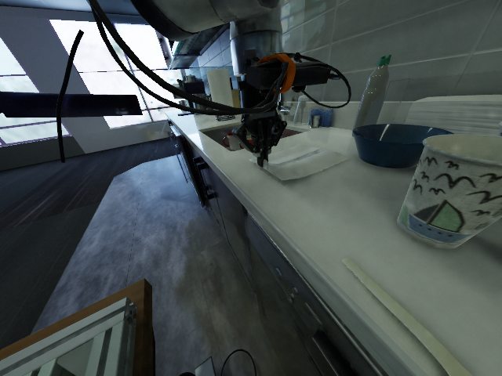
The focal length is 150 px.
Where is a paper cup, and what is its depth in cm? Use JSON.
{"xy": [468, 180], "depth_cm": 13.5}
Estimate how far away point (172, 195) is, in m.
1.953
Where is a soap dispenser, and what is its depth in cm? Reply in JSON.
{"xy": [300, 117], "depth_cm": 76.0}
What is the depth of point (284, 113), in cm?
85.3
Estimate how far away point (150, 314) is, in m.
0.284
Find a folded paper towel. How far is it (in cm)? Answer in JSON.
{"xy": [318, 160], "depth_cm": 40.0}
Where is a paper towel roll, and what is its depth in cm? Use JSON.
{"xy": [223, 88], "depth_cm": 107.9}
